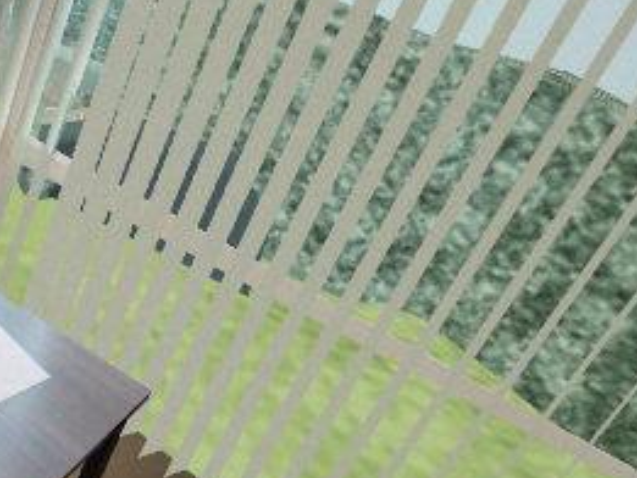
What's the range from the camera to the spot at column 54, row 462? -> About 4.3 feet
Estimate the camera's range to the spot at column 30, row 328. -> About 5.3 feet
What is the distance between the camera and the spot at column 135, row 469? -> About 8.1 feet
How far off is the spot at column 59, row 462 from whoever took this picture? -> About 4.3 feet
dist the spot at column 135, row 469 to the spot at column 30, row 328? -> About 3.4 feet
